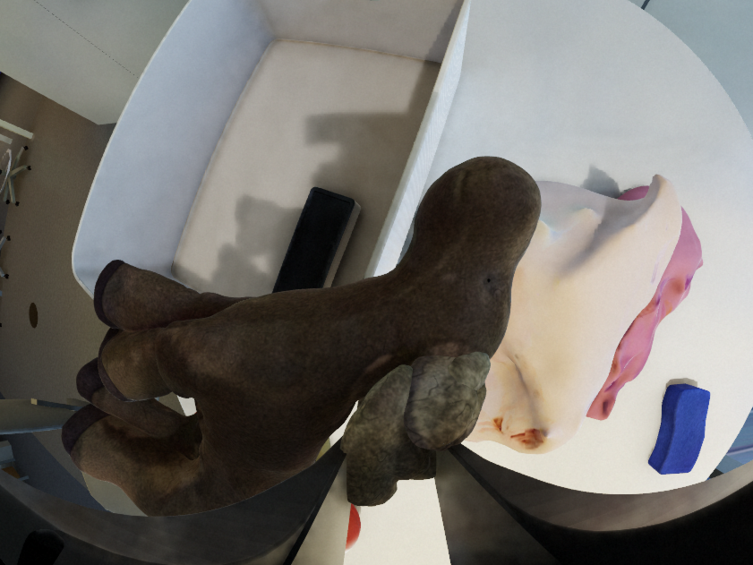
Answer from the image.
remaining gripper advance to the dark grey block? Round it. Answer: 9 in
remaining gripper advance to the blue sponge? Round it. Answer: 3 in
wrist camera: gripper needs up or down to point at the blue sponge? Answer: Down
how much left or right till im lined up with the blue sponge
Round it. Answer: Right 13 in
So is the dark grey block left of the fingers, or right of them? Answer: Left
